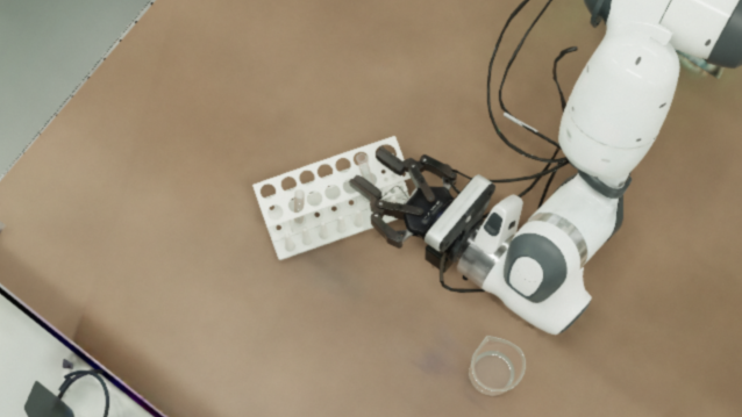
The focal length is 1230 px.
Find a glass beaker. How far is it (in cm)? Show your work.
Location: (496, 372)
Edges: (474, 353), (518, 382)
Size in the image = √((518 - 474)² + (382 - 353)²) = 53 px
Physical size ≈ 7.5 cm
Depth = focal length · physical size / size in the image = 1230 · 7.5 / 53 = 174.1 cm
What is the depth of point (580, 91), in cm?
139.6
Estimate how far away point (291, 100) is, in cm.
194.7
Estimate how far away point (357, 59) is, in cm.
195.1
